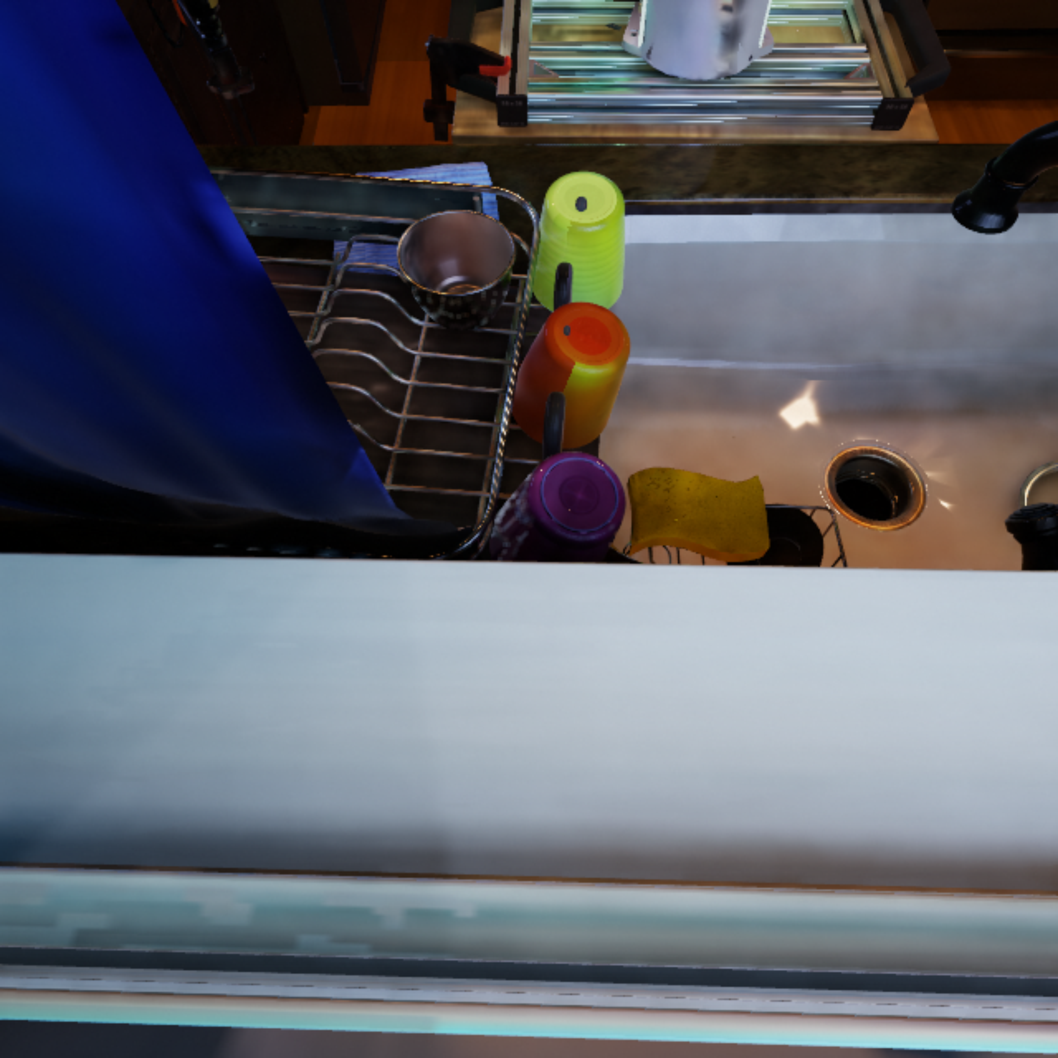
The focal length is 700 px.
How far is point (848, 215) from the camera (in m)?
0.721
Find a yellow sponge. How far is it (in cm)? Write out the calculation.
Location: (739, 506)
Edges: (631, 510), (766, 519)
Span in the image = √((766 - 631)² + (519 - 510)²) = 135 px
Real span ≈ 11.7 cm
Distance from the camera = focal length · real span / span in the image = 700 · 11.7 / 135 = 60.7 cm
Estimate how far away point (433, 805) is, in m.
0.190
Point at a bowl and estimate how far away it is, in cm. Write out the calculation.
Location: (453, 245)
Edges: (440, 325), (466, 210)
Span in the image = √((466 - 440)² + (325 - 210)²) = 118 px
Real span ≈ 9.1 cm
Distance from the camera = focal length · real span / span in the image = 700 · 9.1 / 118 = 54.0 cm
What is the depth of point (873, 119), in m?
0.863
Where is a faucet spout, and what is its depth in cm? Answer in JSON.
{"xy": [972, 204], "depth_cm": 40.0}
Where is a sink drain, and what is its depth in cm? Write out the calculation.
Location: (878, 485)
Edges: (825, 488), (924, 488)
Span in the image = 924 - 825 = 99 px
Real span ≈ 11.4 cm
Distance from the camera = focal length · real span / span in the image = 700 · 11.4 / 99 = 80.6 cm
